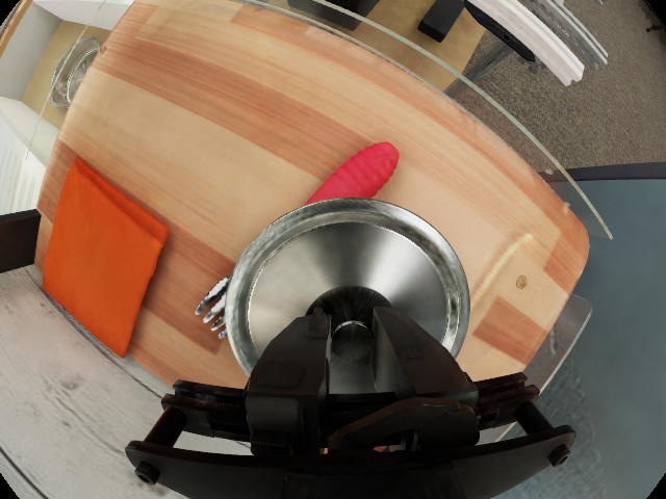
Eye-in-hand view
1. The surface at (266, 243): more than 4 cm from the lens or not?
Yep.
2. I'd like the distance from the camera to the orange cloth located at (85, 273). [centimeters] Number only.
13.1
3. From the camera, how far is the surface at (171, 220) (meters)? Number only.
0.134
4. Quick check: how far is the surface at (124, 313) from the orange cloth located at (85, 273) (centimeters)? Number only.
4.1
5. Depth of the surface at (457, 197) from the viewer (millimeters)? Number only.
134
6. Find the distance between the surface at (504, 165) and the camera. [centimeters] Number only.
13.2
